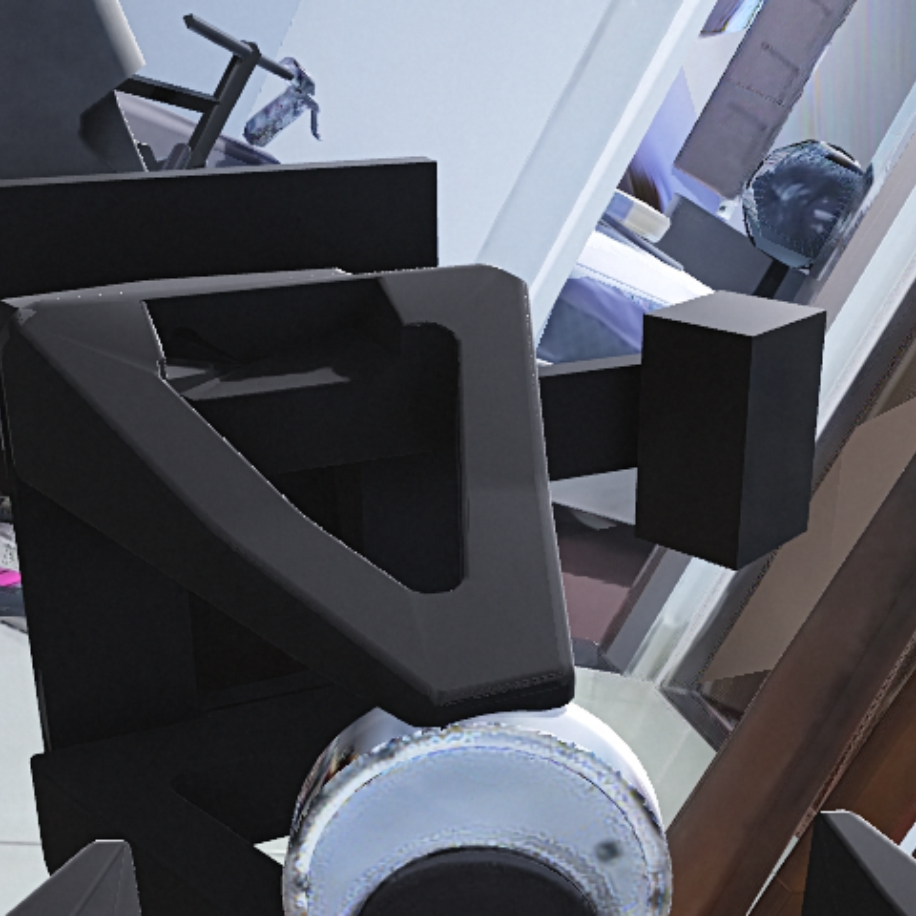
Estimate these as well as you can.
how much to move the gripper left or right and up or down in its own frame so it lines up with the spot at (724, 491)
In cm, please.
right 4.4cm, then down 2.6cm
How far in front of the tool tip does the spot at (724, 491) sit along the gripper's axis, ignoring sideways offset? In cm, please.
around 11.8cm
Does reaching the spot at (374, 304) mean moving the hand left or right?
left
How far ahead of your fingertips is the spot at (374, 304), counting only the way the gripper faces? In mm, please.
around 80mm
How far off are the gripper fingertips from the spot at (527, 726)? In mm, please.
around 14mm
